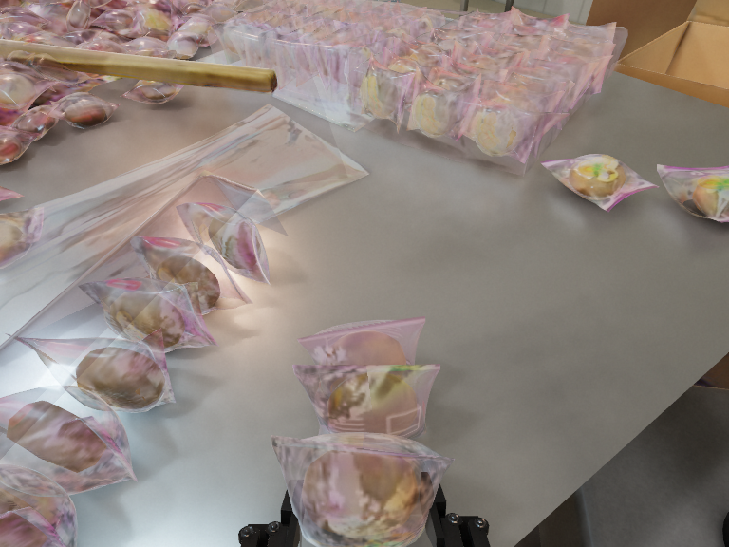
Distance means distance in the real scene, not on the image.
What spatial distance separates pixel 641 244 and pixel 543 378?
185 mm

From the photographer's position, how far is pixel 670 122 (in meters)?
0.512

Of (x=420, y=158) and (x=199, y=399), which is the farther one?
(x=420, y=158)

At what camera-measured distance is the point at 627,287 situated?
330mm

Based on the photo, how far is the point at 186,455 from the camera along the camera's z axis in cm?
25.4

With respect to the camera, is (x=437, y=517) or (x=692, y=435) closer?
(x=437, y=517)

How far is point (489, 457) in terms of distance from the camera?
0.800ft

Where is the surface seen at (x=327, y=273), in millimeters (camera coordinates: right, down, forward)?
(-33, 0, 358)

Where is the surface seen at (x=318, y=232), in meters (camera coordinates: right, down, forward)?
(-0.046, -0.042, 0.398)

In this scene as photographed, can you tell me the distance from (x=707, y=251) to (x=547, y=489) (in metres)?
0.277

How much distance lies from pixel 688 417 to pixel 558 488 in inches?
21.02

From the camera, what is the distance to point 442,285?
0.341 metres

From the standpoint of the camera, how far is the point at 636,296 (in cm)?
32.3

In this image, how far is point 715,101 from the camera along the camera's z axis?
0.606 m

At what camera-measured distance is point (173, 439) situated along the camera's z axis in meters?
0.261

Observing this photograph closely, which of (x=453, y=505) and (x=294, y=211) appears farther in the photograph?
(x=294, y=211)

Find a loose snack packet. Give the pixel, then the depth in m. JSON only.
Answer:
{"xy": [617, 179], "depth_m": 0.388}

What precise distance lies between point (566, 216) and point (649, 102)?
313 millimetres
